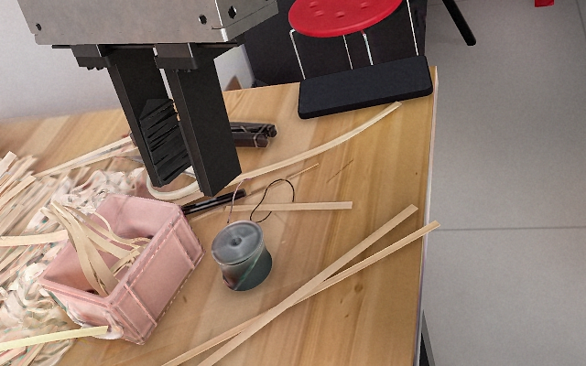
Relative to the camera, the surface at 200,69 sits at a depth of 30.0 centimetres.
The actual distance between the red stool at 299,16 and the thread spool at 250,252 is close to 118.7 centimetres.
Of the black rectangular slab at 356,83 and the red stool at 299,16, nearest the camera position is the black rectangular slab.
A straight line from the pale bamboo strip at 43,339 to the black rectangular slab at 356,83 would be 42.8 centimetres long.
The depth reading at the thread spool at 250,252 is 48.5 centimetres.
